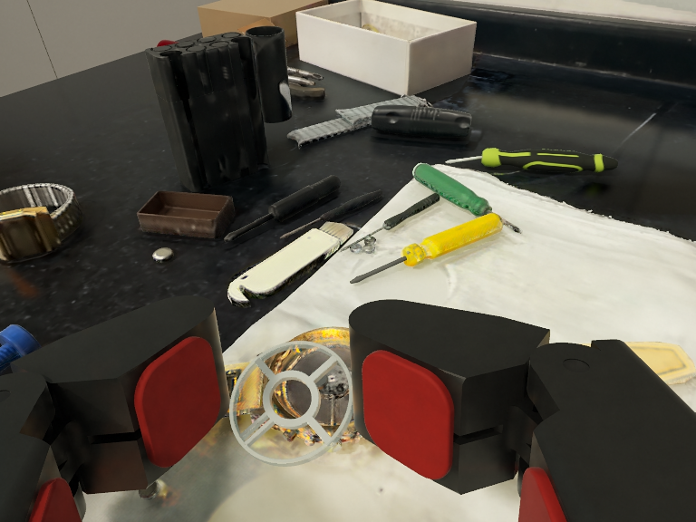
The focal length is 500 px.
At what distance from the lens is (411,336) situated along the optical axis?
14.0 centimetres

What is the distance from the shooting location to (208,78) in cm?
30.5

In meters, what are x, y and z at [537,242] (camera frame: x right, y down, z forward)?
(0.107, -0.010, 0.282)

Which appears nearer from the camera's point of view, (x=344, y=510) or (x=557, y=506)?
(x=557, y=506)

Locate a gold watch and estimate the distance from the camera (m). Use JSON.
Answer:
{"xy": [41, 236], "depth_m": 0.284}

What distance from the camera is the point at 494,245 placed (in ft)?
0.921

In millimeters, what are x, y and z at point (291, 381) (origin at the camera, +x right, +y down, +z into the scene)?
(-23, 49, 202)

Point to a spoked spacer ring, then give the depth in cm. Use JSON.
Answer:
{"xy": [309, 415], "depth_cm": 16.6}

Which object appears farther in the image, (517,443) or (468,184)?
(468,184)

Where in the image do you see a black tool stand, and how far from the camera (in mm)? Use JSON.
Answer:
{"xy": [252, 49], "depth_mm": 313}

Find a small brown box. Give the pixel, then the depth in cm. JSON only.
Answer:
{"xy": [206, 220], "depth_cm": 28.9}

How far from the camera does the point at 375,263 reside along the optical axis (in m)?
0.271

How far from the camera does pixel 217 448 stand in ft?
0.615

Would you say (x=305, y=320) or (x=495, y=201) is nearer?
(x=305, y=320)

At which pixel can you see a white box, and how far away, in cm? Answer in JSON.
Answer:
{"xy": [399, 51], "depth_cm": 44.2}

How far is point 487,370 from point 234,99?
0.259m

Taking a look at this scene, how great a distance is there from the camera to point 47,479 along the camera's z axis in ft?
0.334

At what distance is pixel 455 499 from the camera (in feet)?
0.559

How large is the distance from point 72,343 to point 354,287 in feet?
0.454

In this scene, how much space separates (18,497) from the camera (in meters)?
0.092

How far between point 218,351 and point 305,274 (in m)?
0.109

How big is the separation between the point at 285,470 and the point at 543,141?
31.9 cm
